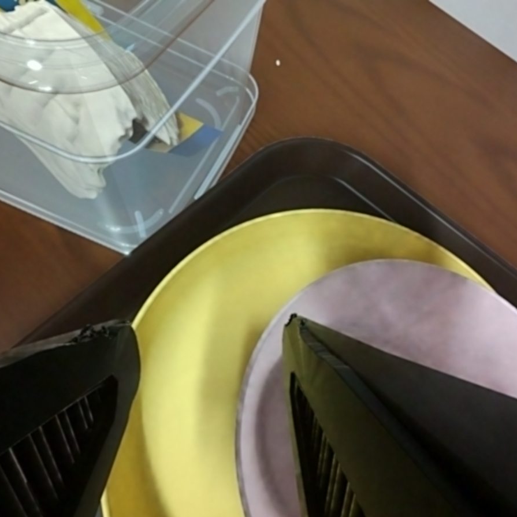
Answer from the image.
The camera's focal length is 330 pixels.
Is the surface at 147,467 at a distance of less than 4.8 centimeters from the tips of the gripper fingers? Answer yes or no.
no

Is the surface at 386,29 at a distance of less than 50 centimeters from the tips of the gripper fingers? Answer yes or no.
yes

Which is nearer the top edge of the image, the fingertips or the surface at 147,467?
the fingertips

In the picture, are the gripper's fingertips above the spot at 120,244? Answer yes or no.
no

